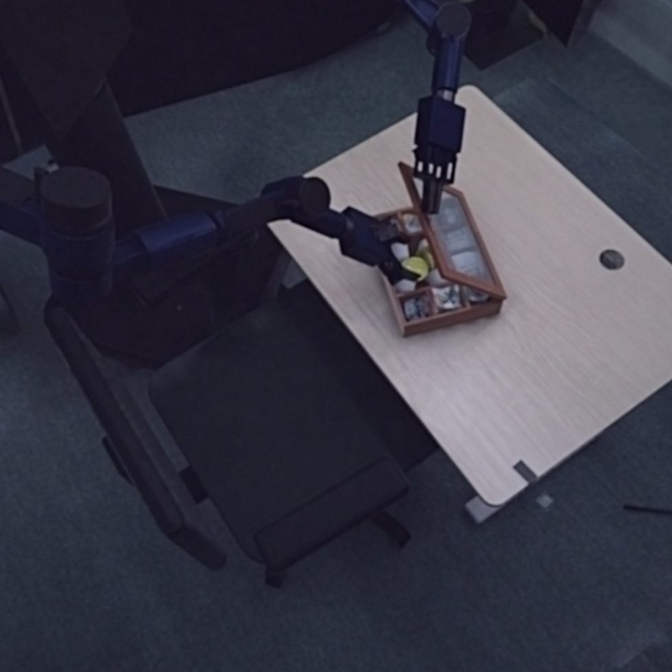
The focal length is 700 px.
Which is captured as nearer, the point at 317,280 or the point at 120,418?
the point at 120,418

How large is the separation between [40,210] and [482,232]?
0.908 m

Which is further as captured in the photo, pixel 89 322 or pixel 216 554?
pixel 89 322

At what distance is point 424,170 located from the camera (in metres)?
1.200

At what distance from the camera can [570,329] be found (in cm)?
132.7

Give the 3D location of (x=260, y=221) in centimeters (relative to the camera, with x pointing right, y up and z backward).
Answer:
(-11.1, 16.7, -102.1)

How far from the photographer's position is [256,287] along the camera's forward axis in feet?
5.790

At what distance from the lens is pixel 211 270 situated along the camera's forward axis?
135.5cm

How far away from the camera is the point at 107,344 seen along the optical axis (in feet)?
5.632

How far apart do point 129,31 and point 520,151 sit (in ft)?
2.744

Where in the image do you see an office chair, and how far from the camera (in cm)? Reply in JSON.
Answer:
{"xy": [318, 469], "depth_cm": 138.4}

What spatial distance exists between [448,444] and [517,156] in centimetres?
68.3

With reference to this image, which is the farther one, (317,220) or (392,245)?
(392,245)

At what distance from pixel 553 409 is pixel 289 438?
51.7 cm

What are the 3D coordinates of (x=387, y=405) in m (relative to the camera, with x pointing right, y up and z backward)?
(0.106, -0.143, -1.437)

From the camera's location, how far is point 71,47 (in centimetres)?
114.2

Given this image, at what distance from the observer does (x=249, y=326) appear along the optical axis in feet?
5.056

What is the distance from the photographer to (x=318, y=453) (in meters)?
1.399
